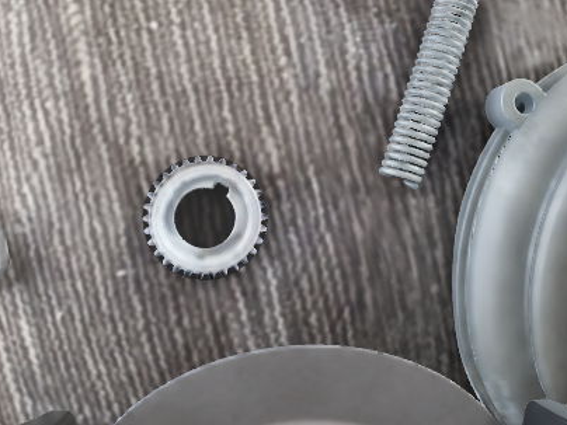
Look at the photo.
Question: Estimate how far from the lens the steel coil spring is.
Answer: Approx. 0.149 meters

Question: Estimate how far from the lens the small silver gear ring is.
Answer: Approx. 0.163 meters

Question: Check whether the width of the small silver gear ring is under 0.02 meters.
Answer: No

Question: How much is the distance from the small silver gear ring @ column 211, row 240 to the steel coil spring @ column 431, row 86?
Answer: Approx. 0.074 meters

